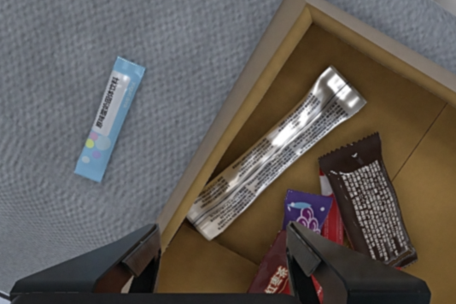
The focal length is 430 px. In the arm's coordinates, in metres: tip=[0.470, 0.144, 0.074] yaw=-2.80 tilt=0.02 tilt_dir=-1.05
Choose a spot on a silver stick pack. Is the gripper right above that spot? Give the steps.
Silver stick pack: pixel (253, 172)
Spot straight below the gripper: (228, 134)
Error right in the image: about 0.019 m
Error up in the image: about -0.022 m
Image right, in the arm's axes = (cos(yaw), sin(yaw)) = (cos(-2.80), sin(-2.80)) = (-0.942, -0.335)
Image up, in the arm's axes = (-sin(yaw), cos(yaw)) = (0.335, -0.942)
Move = error right * image right + error up * image up = 0.019 * (-0.942, -0.335) + (-0.022) * (0.335, -0.942) = (-0.025, 0.014) m
Target = tip + move = (0.470, 0.144) + (-0.025, 0.014) = (0.445, 0.158) m
Length of the move = sqrt((-0.025)^2 + 0.014^2) = 0.029 m
Lined up (within 0.02 m)? 0.029 >= 0.02, so no
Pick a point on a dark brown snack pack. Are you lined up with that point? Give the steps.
Dark brown snack pack: pixel (379, 236)
Spot straight below the gripper: (228, 134)
Error right in the image: about 0.111 m
Error up in the image: about -0.068 m
Image right, in the arm's axes = (cos(yaw), sin(yaw)) = (cos(-2.80), sin(-2.80)) = (-0.942, -0.335)
Image up, in the arm's axes = (-sin(yaw), cos(yaw)) = (0.335, -0.942)
Move = error right * image right + error up * image up = 0.111 * (-0.942, -0.335) + (-0.068) * (0.335, -0.942) = (-0.127, 0.027) m
Target = tip + move = (0.470, 0.144) + (-0.127, 0.027) = (0.343, 0.171) m
Length of the move = sqrt((-0.127)^2 + 0.027^2) = 0.130 m
Lined up (within 0.02 m)? 0.130 >= 0.02, so no
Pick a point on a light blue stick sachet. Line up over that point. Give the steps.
Light blue stick sachet: pixel (113, 96)
Spot straight below the gripper: (228, 134)
Error right in the image: about -0.087 m
Error up in the image: about 0.024 m
Image right, in the arm's axes = (cos(yaw), sin(yaw)) = (cos(-2.80), sin(-2.80)) = (-0.942, -0.335)
Image up, in the arm's axes = (-sin(yaw), cos(yaw)) = (0.335, -0.942)
Move = error right * image right + error up * image up = -0.087 * (-0.942, -0.335) + 0.024 * (0.335, -0.942) = (0.090, 0.007) m
Target = tip + move = (0.470, 0.144) + (0.090, 0.007) = (0.560, 0.151) m
Length of the move = sqrt(0.090^2 + 0.007^2) = 0.090 m
Lined up to begin with (within 0.02 m)? 0.090 >= 0.02, so no
